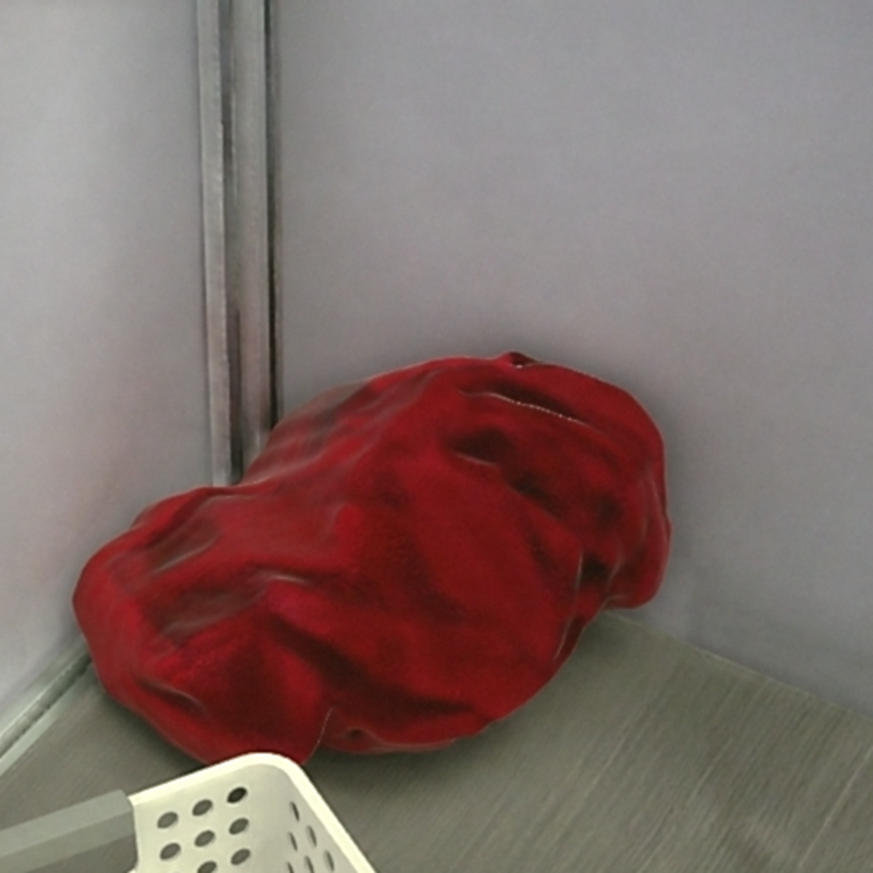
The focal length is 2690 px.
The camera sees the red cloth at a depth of 1.155 m.
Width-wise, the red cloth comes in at 0.255 m.
